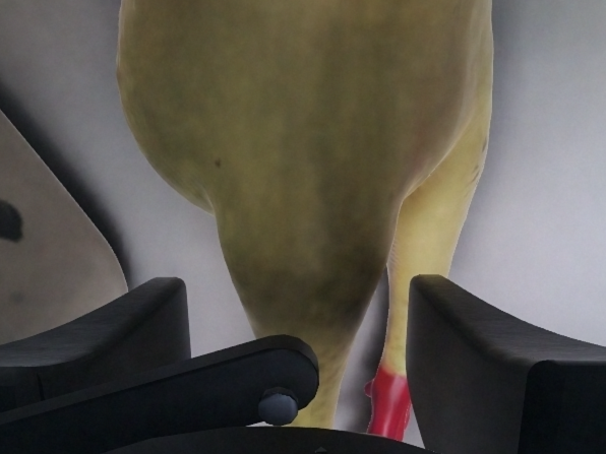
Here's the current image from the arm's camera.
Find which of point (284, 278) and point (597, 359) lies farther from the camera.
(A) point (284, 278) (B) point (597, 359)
(A) point (284, 278)
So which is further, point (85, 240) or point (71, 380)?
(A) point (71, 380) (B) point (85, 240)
(B) point (85, 240)
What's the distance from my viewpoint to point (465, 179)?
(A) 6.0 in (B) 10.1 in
(A) 6.0 in
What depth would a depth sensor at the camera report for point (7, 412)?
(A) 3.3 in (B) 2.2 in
(B) 2.2 in
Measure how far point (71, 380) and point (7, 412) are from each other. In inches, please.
0.7 in
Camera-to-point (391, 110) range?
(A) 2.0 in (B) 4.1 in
(B) 4.1 in
